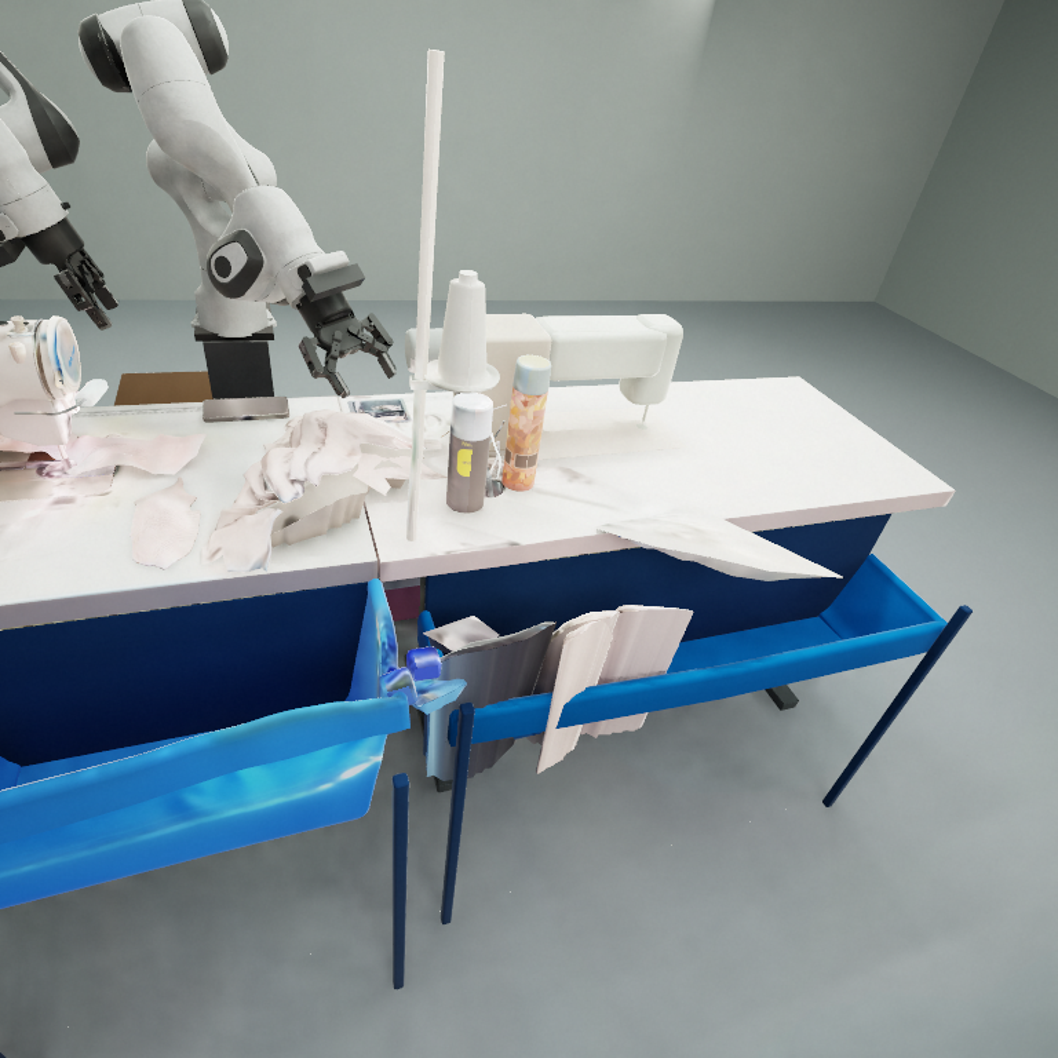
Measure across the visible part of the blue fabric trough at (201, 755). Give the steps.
Physical span ≈ 34.6 cm
Endpoints: (181, 606), (215, 853)
Apparent span = sqrt((215 - 181)^2 + (853 - 606)^2) = 249 px
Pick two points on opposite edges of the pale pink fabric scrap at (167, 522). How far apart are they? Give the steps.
Physical span ≈ 9.7 cm
Endpoints: (133, 518), (198, 526)
Apparent span = sqrt((198 - 133)^2 + (526 - 518)^2) = 65 px
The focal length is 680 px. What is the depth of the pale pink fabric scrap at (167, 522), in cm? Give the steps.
Depth = focal length * physical span / apparent span = 680 * 9.7 / 65 = 101.5 cm
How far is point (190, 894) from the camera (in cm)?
133.6
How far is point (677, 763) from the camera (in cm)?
171.0
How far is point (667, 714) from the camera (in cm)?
183.0
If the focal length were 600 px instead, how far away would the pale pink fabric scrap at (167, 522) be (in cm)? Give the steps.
Depth = focal length * physical span / apparent span = 600 * 9.7 / 65 = 89.5 cm
